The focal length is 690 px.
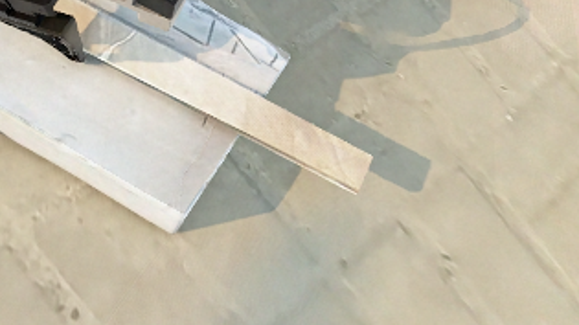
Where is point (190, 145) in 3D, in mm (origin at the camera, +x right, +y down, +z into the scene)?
(-88, -15, 621)

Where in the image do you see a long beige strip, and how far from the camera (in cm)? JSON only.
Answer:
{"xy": [252, 111], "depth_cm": 63.8}

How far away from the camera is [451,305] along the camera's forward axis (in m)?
0.73

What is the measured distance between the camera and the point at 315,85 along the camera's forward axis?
764mm

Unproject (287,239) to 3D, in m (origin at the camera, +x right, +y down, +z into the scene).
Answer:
(-0.001, 0.079, 0.703)

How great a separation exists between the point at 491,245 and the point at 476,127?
142mm

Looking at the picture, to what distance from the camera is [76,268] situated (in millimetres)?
643

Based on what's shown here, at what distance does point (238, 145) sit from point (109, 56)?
0.17 m

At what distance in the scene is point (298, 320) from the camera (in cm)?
68.2

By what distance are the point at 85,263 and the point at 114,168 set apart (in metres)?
0.11

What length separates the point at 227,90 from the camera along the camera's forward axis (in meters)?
0.64

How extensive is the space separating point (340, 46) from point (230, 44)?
0.17m

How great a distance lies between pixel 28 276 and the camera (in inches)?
24.86

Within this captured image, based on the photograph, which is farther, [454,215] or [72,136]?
[454,215]

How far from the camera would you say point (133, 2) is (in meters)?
0.52

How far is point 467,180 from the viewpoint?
0.78 metres

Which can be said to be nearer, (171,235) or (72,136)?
(72,136)
